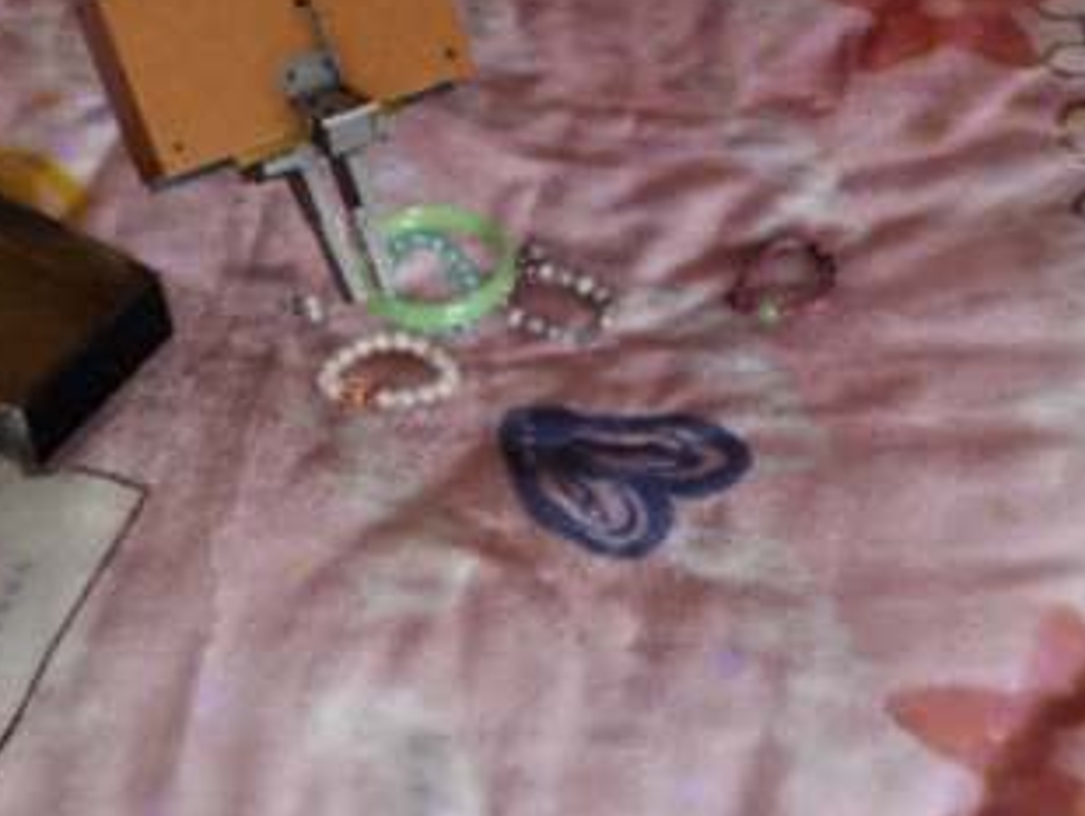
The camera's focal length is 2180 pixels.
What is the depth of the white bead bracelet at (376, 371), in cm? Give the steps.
Real size ≈ 7.0 cm
Opposite edges: (318, 371), (457, 371)
Size in the image = 457 - 318 = 139 px
Distance = focal length × real size / size in the image = 2180 × 7.0 / 139 = 109.8 cm
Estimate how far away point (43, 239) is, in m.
1.109
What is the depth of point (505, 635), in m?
0.984
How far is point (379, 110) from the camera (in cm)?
98.6
